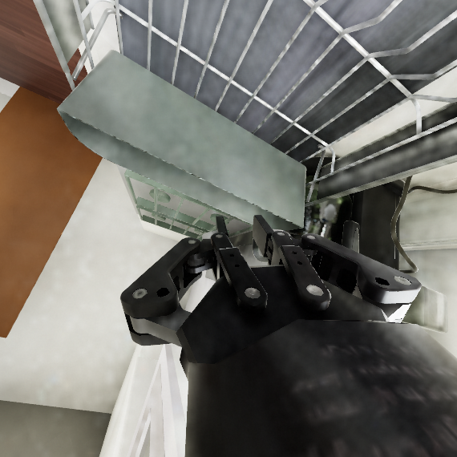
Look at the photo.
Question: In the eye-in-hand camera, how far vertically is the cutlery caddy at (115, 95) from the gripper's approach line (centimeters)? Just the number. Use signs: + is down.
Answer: -11.5

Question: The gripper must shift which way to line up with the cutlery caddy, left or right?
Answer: left

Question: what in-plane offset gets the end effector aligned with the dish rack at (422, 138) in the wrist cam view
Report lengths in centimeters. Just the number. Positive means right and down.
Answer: 17.3, -7.4

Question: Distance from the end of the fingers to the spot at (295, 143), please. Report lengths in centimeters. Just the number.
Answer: 20.6

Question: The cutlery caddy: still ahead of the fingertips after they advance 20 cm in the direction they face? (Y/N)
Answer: N

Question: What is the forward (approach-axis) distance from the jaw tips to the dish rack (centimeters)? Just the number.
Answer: 2.2

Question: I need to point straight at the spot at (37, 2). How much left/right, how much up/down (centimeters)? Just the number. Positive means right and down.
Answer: -13.9, -15.6

